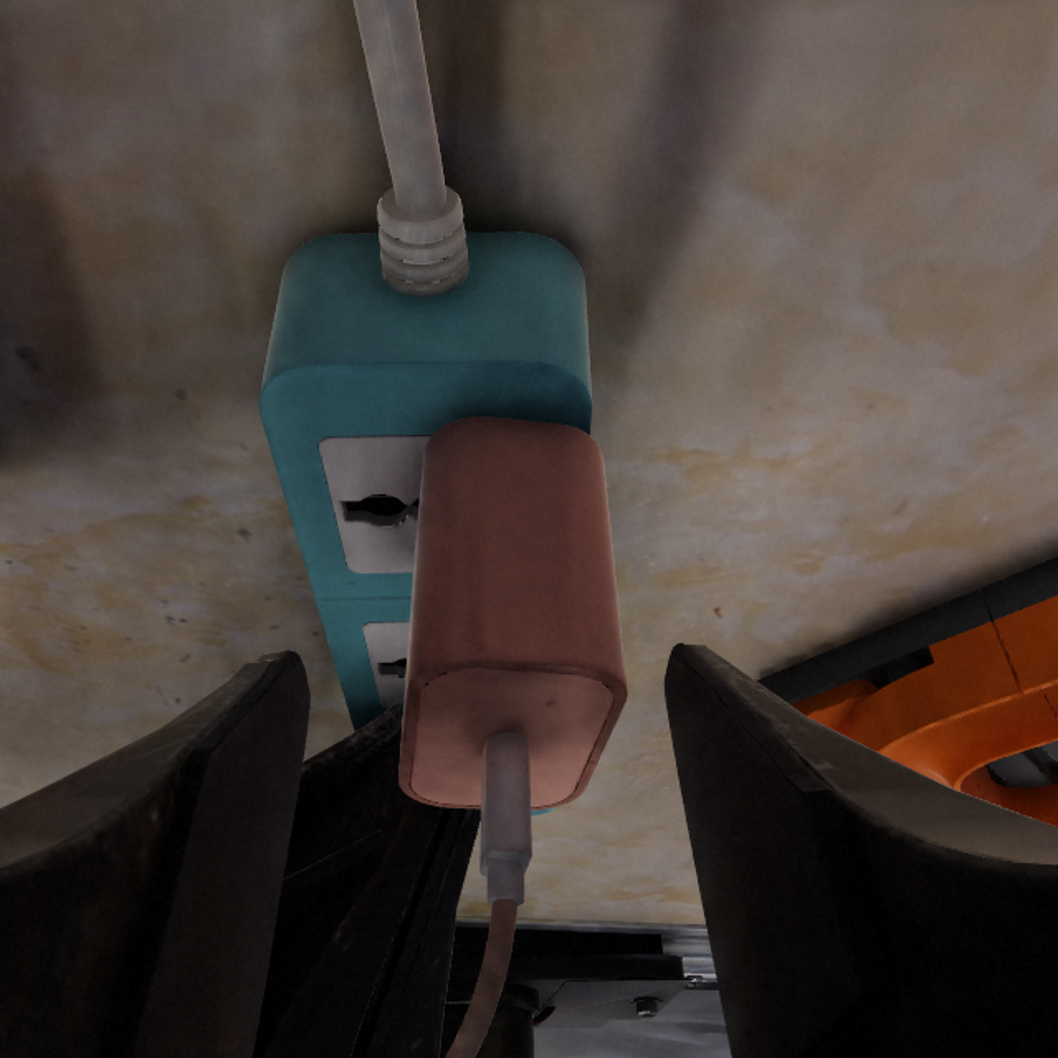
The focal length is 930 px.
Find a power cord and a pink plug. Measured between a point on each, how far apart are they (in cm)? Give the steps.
Power cord: pixel (400, 124), depth ≈ 11.9 cm
Pink plug: pixel (539, 716), depth ≈ 12.0 cm
Difference across the image ≈ 7.8 cm
Depth difference = 12.0 - 11.9 = 0.1 cm
Straight-line distance = √(difference across the image² + depth difference²) = √(7.8² + 0.1²) = 7.8 cm
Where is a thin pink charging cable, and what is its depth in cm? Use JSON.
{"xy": [495, 969], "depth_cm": 10.9}
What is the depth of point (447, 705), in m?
0.117
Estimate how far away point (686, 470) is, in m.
0.194
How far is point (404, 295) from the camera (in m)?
0.138
